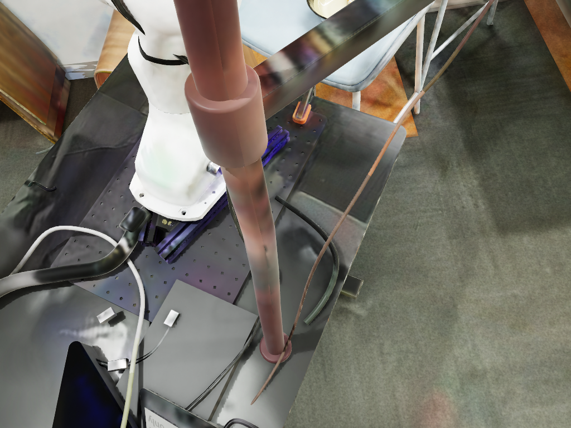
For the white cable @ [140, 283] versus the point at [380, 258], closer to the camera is the white cable @ [140, 283].
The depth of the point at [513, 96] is 180.4 centimeters.
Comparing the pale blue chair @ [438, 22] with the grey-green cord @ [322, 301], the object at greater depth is the pale blue chair.
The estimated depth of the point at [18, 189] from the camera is 179.5 centimeters.
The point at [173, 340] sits 68.9 centimeters from the camera.
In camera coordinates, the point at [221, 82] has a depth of 22.3 centimeters.
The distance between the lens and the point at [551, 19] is 195.5 centimeters.
